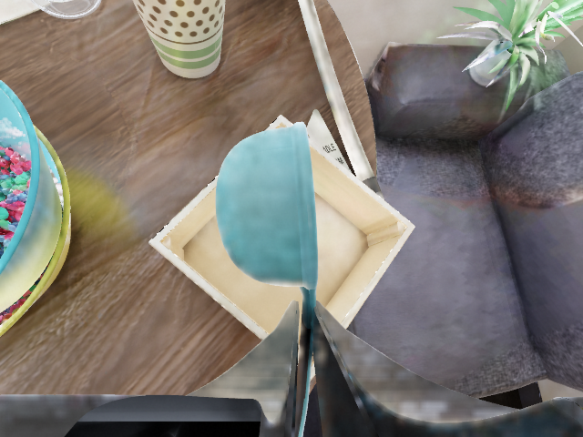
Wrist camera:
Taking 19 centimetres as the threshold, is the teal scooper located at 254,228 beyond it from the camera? Nope
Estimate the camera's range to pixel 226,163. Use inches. 3.9 inches
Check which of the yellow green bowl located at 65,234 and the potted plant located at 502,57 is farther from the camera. The potted plant
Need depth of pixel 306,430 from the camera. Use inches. 45.0 inches
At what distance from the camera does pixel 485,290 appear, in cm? 100.4 centimetres
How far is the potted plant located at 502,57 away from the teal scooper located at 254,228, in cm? 112.8 centimetres
